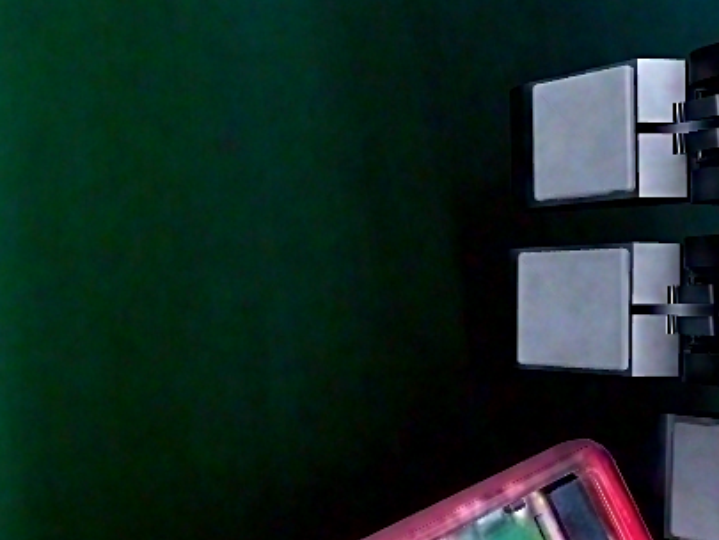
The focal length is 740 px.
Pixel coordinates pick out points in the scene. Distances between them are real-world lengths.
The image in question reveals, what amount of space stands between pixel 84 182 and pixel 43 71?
0.100 feet

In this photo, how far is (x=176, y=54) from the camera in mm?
196

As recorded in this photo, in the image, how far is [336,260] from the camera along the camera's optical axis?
202mm

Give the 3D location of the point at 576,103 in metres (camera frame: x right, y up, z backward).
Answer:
(0.044, 0.035, -0.178)

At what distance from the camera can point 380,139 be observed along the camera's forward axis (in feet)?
0.744

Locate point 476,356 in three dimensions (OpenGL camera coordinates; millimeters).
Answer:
(30, -24, -218)

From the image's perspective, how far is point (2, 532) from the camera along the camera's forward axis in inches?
5.22

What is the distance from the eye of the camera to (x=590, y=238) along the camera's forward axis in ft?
0.858

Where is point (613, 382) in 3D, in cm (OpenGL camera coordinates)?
(7.1, -3.4, -24.4)

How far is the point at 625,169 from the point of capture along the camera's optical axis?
0.172 meters

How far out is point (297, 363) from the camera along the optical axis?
185 mm

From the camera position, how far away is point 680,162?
177 mm

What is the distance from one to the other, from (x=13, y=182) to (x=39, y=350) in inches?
1.60

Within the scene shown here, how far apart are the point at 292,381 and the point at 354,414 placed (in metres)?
0.019

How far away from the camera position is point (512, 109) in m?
0.190

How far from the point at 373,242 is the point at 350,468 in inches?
2.48
